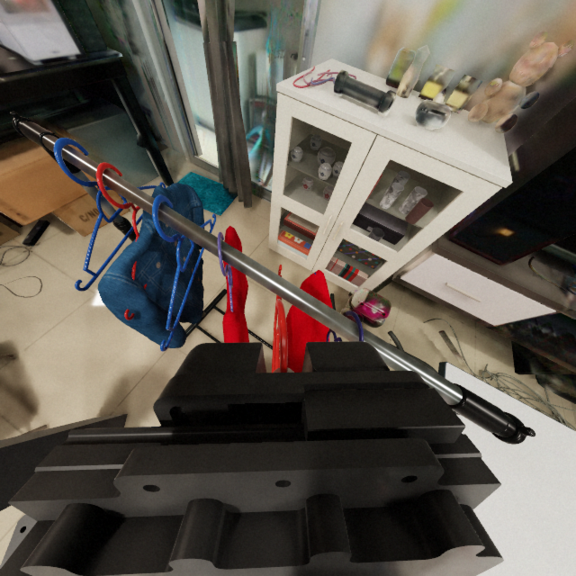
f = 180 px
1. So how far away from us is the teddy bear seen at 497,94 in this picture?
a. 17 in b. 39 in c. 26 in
c.
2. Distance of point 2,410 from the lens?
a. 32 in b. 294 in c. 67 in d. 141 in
a.
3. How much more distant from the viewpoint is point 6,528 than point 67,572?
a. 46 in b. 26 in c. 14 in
b.
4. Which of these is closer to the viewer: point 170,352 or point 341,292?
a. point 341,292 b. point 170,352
b.
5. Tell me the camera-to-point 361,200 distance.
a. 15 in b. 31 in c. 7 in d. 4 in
b.
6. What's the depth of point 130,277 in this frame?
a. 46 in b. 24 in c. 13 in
c.
